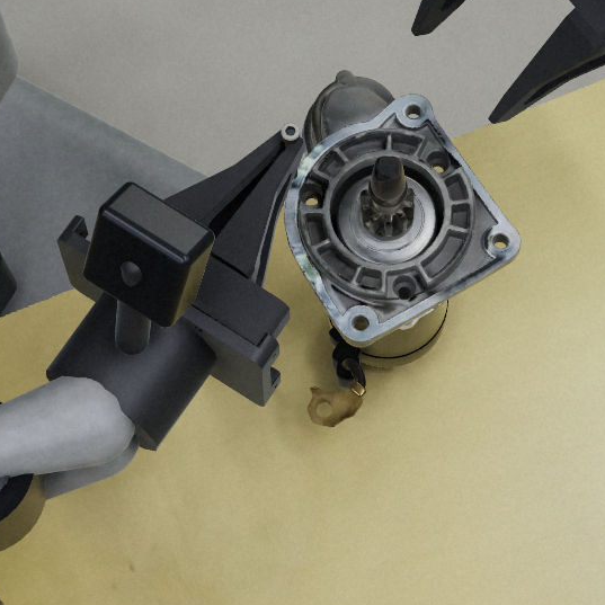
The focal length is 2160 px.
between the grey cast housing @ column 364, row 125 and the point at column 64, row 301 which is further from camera Measured from the camera, the farther of the grey cast housing @ column 364, row 125 and the point at column 64, row 301 is the point at column 64, row 301.
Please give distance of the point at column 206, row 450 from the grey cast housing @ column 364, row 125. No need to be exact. Taking depth into account, the point at column 206, row 450 and the grey cast housing @ column 364, row 125 are 22 cm apart.
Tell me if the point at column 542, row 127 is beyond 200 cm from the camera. no
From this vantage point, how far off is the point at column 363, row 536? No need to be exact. The point at column 363, row 536 is at a depth of 112 cm.
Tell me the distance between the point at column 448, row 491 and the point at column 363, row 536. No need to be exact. The vector from the point at column 448, row 491 to the point at column 363, row 536 has a length of 5 cm.
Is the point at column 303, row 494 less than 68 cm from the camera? no
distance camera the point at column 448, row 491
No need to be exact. The point at column 448, row 491 has a depth from the camera of 112 cm.
